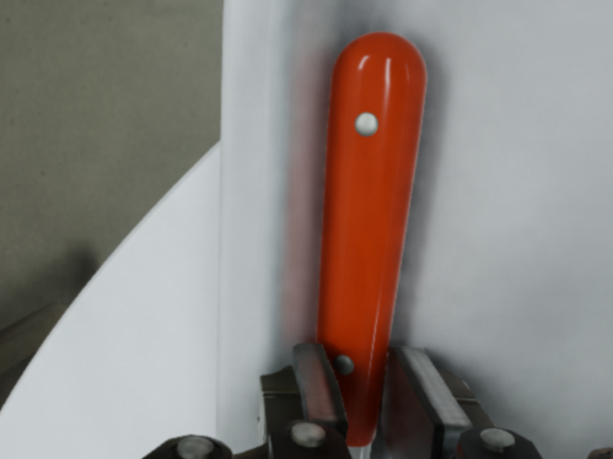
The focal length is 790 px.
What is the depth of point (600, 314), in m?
0.151
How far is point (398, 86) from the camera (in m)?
0.145
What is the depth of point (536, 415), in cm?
16.2
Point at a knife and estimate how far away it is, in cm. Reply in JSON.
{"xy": [360, 95], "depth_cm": 14.7}
